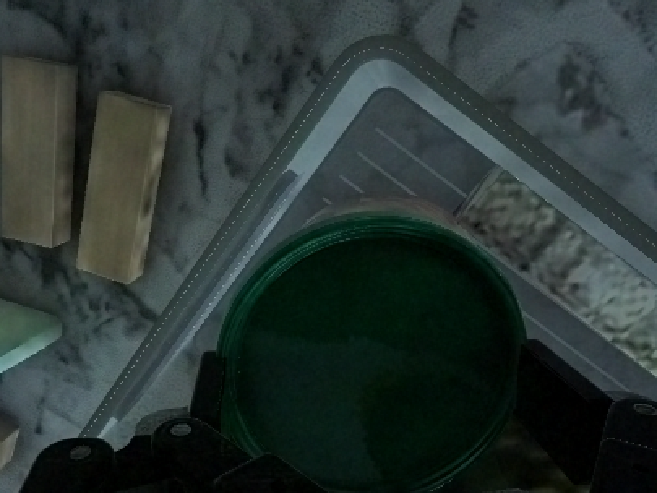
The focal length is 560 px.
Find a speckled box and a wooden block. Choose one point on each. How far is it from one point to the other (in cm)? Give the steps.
Speckled box: at (550, 235), depth ≈ 19.3 cm
Wooden block: at (23, 128), depth ≈ 22.6 cm
Offset across the image ≈ 20.2 cm
Depth offset = 22.6 − 19.3 = 3.3 cm
Straight-line distance = √(offset across the image² + depth offset²) = √(20.2² + 3.3²) = 20.5 cm
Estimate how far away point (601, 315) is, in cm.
19.8
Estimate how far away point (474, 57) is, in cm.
20.0
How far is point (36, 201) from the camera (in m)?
0.235
